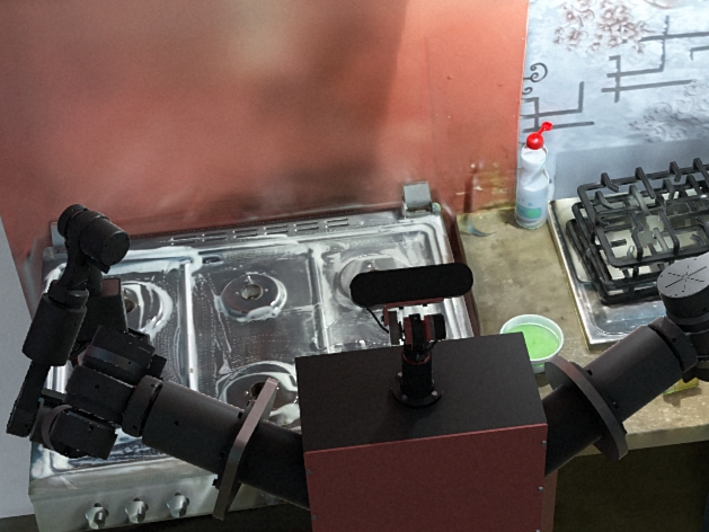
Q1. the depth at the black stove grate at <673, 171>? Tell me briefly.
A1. I'd estimate 2.72 m.

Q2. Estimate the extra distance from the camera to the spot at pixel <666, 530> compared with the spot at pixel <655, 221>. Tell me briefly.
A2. The spot at pixel <666, 530> is farther by 0.49 m.

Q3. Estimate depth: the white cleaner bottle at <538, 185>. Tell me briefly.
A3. About 2.71 m from the camera.

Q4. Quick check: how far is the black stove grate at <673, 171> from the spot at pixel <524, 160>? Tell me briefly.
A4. Somewhere around 0.31 m.

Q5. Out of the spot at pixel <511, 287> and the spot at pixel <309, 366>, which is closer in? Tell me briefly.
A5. The spot at pixel <309, 366>.

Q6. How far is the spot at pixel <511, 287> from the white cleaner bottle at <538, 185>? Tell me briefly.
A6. Just about 0.22 m.

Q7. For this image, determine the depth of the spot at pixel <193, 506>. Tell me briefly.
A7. Depth: 2.32 m.

